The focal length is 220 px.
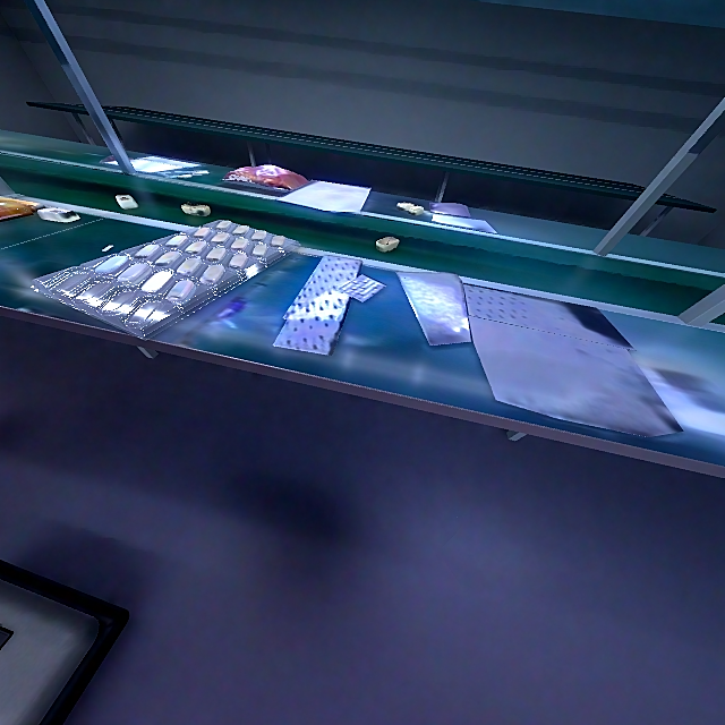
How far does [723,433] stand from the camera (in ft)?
1.101

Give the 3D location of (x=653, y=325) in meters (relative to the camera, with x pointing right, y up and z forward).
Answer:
(0.707, 0.090, 0.527)

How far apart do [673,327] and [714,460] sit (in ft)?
1.358

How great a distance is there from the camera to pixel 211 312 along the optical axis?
0.408 meters

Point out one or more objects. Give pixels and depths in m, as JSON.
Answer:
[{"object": "clear plastic tray", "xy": [100, 305], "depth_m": 0.367}, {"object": "shiny silvery-white sheet", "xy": [434, 293], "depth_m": 0.521}, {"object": "large grey-lilac sheet", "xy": [599, 381], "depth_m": 0.381}, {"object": "white dotted strip", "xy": [305, 321], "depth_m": 0.411}, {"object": "green conveyor belt", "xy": [565, 279], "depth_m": 0.667}]

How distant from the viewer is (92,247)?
1.704ft

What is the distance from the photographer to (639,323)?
1.732ft

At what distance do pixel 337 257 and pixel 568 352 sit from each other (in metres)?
0.571

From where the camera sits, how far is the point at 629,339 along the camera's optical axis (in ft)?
1.573

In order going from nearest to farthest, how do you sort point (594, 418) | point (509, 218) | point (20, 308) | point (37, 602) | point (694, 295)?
point (594, 418), point (20, 308), point (37, 602), point (694, 295), point (509, 218)

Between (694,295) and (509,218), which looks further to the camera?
(509,218)

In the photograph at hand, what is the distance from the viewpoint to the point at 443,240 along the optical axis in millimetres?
787

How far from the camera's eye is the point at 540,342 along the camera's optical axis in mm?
438

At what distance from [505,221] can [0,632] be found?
79.05 inches

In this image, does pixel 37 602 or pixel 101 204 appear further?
pixel 101 204

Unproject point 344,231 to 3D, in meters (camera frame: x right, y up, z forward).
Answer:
(-0.061, 0.455, 0.754)

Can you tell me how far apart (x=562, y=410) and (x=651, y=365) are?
11.40 inches

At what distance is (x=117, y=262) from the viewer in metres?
0.449
